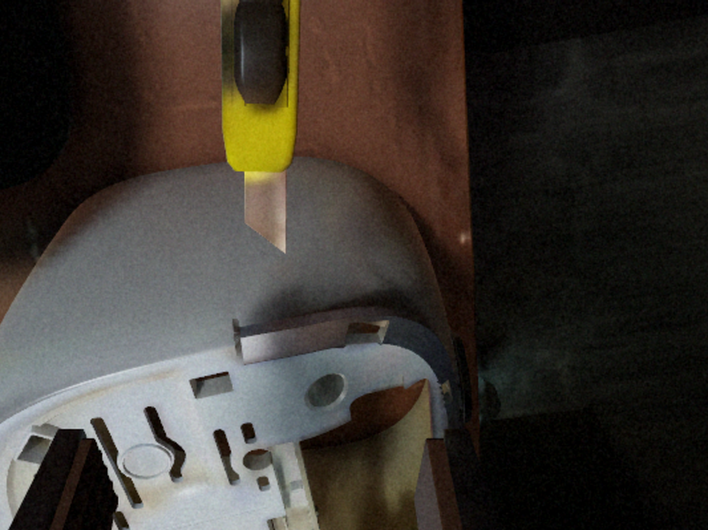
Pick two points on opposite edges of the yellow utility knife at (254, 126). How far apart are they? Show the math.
Real span ≈ 1.5 cm
Opposite edges: (221, 126), (297, 126)
Span in pixels = 297 − 221 = 76 px
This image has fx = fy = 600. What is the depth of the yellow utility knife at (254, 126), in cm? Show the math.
Depth = focal length × real span ÷ span in pixels = 600 × 1.5 ÷ 76 = 11.8 cm
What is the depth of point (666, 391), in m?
1.290
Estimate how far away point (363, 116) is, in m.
0.285
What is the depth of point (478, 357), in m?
1.246
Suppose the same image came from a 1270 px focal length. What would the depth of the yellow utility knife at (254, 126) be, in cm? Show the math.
Depth = focal length × real span ÷ span in pixels = 1270 × 1.5 ÷ 76 = 25.1 cm
